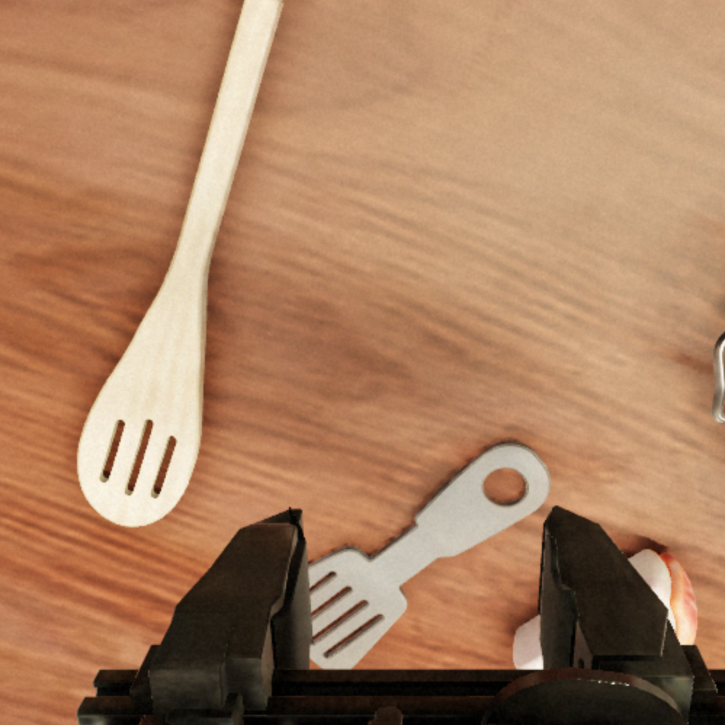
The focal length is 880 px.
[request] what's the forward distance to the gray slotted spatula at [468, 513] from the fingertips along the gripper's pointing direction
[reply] ~0.078 metres
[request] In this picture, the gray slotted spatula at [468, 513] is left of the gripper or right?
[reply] right
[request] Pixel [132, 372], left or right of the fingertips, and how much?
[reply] left: 0.078 metres
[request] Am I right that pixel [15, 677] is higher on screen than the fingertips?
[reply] no
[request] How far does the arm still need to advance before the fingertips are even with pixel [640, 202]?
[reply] ~0.079 metres
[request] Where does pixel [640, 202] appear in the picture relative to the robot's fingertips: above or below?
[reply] above
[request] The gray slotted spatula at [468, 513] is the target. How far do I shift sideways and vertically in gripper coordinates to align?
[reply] right: 0.012 metres; down: 0.030 metres
